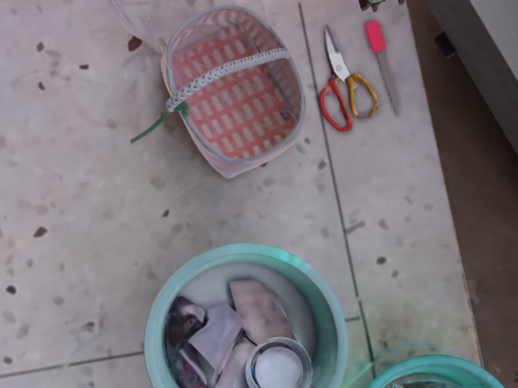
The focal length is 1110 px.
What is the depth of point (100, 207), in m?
2.109
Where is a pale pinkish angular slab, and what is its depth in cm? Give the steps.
Location: (269, 312)
Edges: (240, 316), (281, 303)
Span in pixels = sqrt((281 - 240)^2 + (316 - 303)^2) = 43 px
Actual span ≈ 7.5 cm
Distance from the camera = focal length * actual span / span in pixels = 1110 * 7.5 / 43 = 193.6 cm
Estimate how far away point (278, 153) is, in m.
1.994
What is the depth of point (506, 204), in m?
2.191
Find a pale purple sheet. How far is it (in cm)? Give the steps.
Location: (215, 346)
Edges: (203, 356), (236, 312)
Span in pixels = sqrt((236 - 203)^2 + (356 - 312)^2) = 55 px
Actual span ≈ 9.4 cm
Distance from the camera = focal length * actual span / span in pixels = 1110 * 9.4 / 55 = 189.7 cm
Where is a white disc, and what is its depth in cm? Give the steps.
Location: (282, 364)
Edges: (254, 367), (302, 367)
Span in pixels = 302 - 254 = 48 px
Actual span ≈ 8.2 cm
Distance from the camera = focal length * actual span / span in pixels = 1110 * 8.2 / 48 = 189.6 cm
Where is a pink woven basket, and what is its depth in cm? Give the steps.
Location: (239, 126)
Edges: (160, 64), (306, 120)
Span in pixels = sqrt((306 - 160)^2 + (120 - 64)^2) = 156 px
Actual span ≈ 27.7 cm
Distance from the camera = focal length * actual span / span in pixels = 1110 * 27.7 / 156 = 197.1 cm
